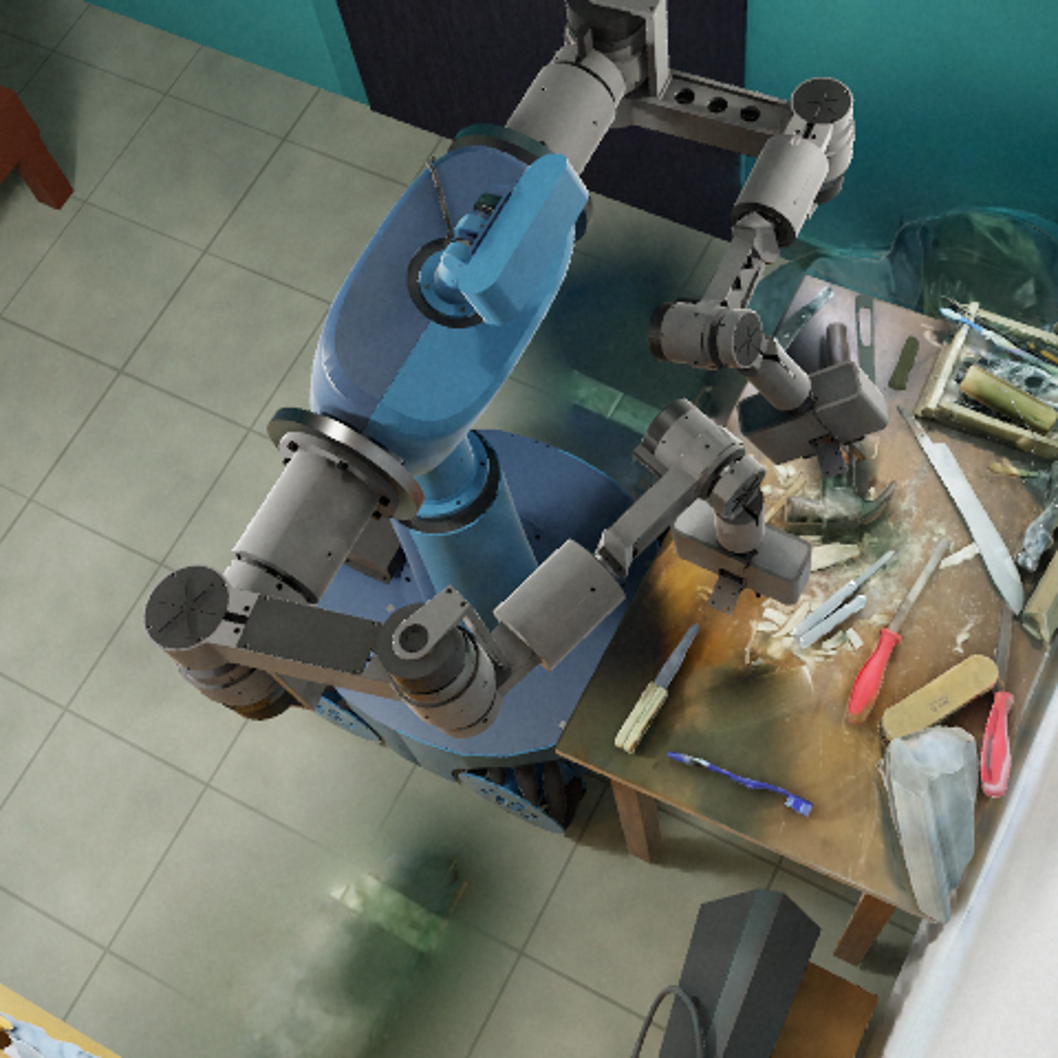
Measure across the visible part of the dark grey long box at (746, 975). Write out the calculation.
True size ~ 15.2 cm
Edge pixels: (687, 952), (795, 995)
Size in the image = sqrt((795 - 687)**2 + (995 - 952)**2) = 116 px
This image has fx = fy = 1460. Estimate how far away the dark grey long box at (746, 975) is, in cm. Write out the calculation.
Depth = focal length * true size / size in the image = 1460 * 15.2 / 116 = 191.3 cm
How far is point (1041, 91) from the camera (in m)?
2.07
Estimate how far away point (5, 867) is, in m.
2.41
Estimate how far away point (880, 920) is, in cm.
183.3
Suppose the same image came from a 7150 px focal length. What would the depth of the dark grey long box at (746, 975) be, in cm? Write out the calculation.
Depth = focal length * true size / size in the image = 7150 * 15.2 / 116 = 936.9 cm
